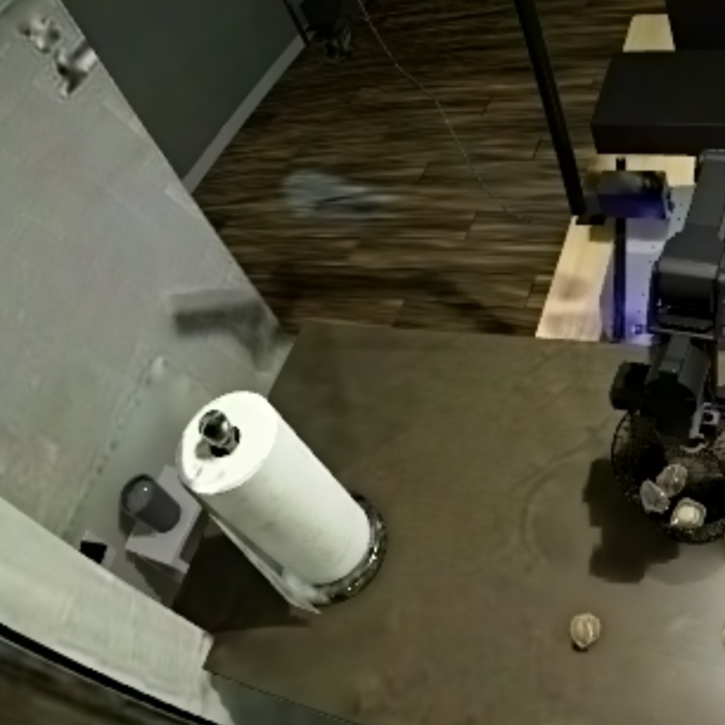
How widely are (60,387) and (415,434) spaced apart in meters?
0.885

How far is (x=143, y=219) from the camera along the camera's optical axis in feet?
5.860

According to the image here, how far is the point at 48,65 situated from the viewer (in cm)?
148.5

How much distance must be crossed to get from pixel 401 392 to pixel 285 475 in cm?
39.1

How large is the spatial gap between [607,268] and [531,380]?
35.0cm

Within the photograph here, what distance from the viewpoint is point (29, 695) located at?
74.1 cm

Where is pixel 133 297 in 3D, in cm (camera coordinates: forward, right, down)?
(178.9, -55.1, -15.7)

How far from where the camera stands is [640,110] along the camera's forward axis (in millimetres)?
1481

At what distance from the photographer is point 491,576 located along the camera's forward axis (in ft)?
3.220

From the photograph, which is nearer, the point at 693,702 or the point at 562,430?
the point at 693,702

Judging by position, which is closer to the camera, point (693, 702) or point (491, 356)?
point (693, 702)

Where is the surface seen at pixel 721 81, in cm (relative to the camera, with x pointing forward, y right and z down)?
(144.8, 75.7, -61.5)

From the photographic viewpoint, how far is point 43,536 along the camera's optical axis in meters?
0.825

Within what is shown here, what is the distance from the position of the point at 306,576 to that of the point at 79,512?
88.2 cm

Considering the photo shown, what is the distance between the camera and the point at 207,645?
107.9 cm

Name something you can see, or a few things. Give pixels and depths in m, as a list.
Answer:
- black basket (678,536): 0.869 m
- white paper towel roll (259,477): 0.852 m

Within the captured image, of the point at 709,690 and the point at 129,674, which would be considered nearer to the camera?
the point at 709,690

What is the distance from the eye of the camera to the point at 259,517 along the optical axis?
2.936 ft
